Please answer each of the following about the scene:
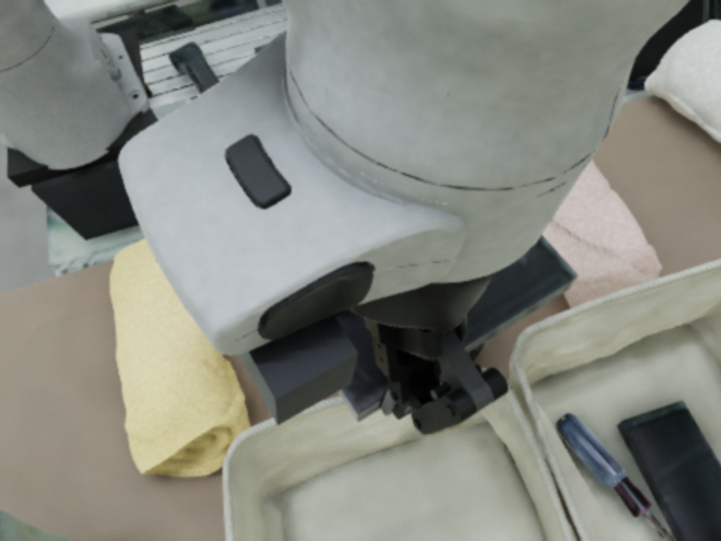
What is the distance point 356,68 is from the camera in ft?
0.402

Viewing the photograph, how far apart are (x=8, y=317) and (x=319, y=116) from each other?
66.1cm

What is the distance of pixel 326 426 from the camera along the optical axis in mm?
485

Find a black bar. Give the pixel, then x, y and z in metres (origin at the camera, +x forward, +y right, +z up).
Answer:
(676,492), at (0.478, 0.261, -0.183)

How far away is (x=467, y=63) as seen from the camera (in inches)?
4.24

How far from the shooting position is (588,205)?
0.548 meters

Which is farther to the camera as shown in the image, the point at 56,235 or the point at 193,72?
the point at 193,72

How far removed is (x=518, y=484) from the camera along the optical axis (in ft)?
1.696

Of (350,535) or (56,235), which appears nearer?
(350,535)

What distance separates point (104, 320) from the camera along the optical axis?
0.657 m

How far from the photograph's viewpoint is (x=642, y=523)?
1.602 ft

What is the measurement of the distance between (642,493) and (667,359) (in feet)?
0.443

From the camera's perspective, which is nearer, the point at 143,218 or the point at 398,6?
the point at 398,6

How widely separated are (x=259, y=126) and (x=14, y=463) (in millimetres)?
585

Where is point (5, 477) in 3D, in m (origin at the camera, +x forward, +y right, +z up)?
(0.592, -0.341, -0.199)

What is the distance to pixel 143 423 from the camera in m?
0.530

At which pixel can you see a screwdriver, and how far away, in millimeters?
(624, 487), 481 millimeters

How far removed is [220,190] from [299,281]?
3.2 cm

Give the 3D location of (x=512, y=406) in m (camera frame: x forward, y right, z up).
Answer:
(0.423, 0.110, -0.098)
